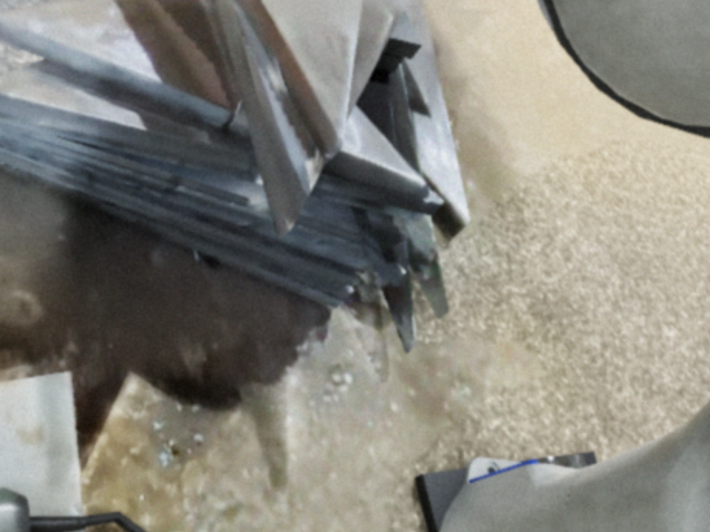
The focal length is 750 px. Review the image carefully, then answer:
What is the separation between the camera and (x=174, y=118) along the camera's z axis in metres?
0.509

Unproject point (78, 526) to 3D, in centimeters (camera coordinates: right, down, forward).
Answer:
(-18.0, 17.0, 47.7)

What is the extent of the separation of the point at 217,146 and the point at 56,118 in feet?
0.351

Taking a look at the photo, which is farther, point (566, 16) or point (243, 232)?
point (243, 232)

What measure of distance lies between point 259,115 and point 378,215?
0.467ft

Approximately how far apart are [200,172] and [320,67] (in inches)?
4.73

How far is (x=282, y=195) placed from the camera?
0.474 metres

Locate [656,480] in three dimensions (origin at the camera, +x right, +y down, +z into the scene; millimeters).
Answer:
(181, 129, 461)

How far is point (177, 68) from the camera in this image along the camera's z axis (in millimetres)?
511

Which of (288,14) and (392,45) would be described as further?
(392,45)

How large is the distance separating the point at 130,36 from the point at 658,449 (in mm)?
442

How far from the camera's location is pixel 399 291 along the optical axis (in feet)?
1.872

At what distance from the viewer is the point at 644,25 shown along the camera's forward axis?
166 millimetres

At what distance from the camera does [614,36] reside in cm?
17.5

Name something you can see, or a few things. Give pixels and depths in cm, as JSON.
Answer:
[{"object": "brown plate", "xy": [187, 75], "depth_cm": 51.2}]

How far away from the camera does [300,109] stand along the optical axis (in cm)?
51.5

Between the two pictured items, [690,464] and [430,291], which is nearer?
[690,464]

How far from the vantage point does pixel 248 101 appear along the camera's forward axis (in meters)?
0.511
